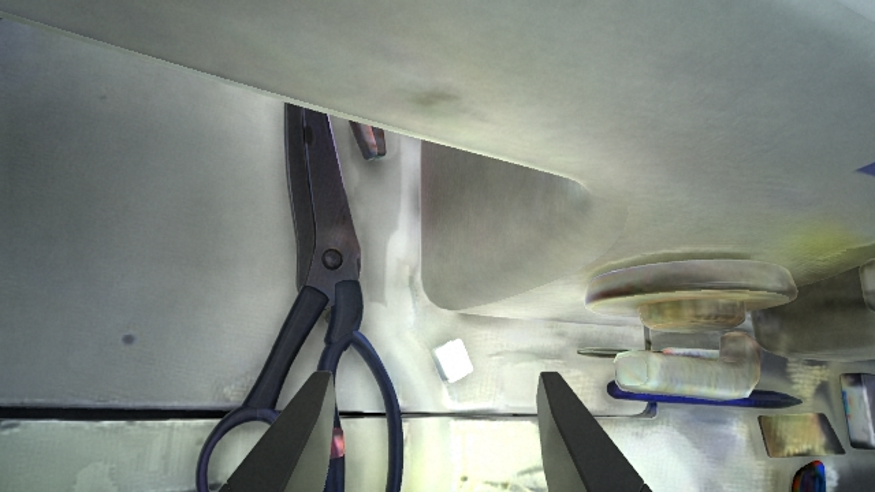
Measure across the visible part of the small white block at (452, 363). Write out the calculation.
True span ≈ 1.7 cm
Endpoints: (444, 343), (459, 378)
Span in pixels = √((459 - 444)² + (378 - 343)²) = 38 px
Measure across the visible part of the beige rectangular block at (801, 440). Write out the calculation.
True span ≈ 2.6 cm
Endpoints: (800, 414), (802, 456)
Span in pixels = √((802 - 800)² + (456 - 414)²) = 42 px
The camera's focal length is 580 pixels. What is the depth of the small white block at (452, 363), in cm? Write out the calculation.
Distance from the camera = focal length × true span / span in pixels = 580 × 1.7 / 38 = 25.9 cm
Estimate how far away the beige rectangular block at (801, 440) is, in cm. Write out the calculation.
Distance from the camera = focal length × true span / span in pixels = 580 × 2.6 / 42 = 35.9 cm
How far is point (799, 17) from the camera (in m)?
0.089
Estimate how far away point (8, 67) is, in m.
0.220
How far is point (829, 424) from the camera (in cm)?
38.4
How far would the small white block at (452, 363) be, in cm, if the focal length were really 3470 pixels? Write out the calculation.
Distance from the camera = focal length × true span / span in pixels = 3470 × 1.7 / 38 = 155.2 cm
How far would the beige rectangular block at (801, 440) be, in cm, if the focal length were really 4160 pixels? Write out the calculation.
Distance from the camera = focal length × true span / span in pixels = 4160 × 2.6 / 42 = 257.5 cm
